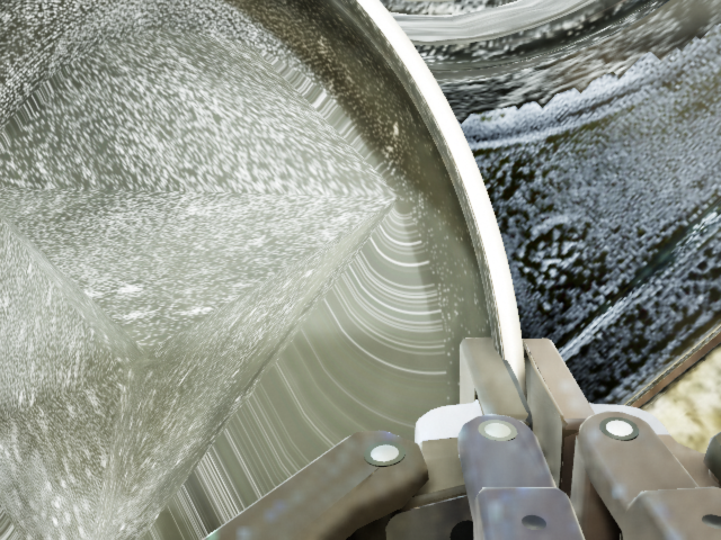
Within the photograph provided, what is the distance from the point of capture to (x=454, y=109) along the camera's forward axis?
0.216 m

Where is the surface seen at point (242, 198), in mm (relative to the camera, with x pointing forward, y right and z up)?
(232, -35, 21)

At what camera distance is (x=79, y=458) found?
269 mm

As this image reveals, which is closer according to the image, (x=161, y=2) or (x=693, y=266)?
(x=693, y=266)

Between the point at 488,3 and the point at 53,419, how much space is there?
0.203 m

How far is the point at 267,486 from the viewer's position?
231 mm

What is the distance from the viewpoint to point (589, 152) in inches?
7.83

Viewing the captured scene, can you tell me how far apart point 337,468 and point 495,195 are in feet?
0.383

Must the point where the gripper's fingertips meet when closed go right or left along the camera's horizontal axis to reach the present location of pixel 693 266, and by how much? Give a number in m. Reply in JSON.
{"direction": "right", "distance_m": 0.046}

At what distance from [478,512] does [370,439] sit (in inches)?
1.00

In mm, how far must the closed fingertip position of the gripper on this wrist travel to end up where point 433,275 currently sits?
43

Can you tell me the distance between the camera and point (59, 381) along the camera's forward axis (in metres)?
0.273

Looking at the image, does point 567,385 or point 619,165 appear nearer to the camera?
point 567,385

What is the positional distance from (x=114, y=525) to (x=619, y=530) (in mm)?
192

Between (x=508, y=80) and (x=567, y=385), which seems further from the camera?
(x=508, y=80)

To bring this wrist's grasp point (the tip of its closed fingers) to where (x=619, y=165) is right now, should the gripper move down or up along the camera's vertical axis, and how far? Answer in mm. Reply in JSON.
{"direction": "up", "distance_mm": 49}

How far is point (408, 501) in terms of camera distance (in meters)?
0.114

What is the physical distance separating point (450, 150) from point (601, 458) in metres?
0.068

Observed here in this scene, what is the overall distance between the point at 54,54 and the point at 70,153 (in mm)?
35

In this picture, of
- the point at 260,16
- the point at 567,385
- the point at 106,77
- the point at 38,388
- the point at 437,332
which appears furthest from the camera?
the point at 38,388

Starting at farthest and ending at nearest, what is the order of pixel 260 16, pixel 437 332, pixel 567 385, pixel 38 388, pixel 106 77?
pixel 38 388
pixel 106 77
pixel 260 16
pixel 437 332
pixel 567 385

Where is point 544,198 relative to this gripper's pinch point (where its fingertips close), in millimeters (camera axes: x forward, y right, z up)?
(36, 17, 42)

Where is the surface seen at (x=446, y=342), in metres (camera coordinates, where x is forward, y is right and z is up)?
(0.202, 0.022, -0.019)

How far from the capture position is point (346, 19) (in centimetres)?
19.9

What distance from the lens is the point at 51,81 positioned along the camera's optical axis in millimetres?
270

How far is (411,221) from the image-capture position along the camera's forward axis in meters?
0.206

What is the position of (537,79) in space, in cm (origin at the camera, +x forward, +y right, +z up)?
(20.4, 4.6, 5.0)
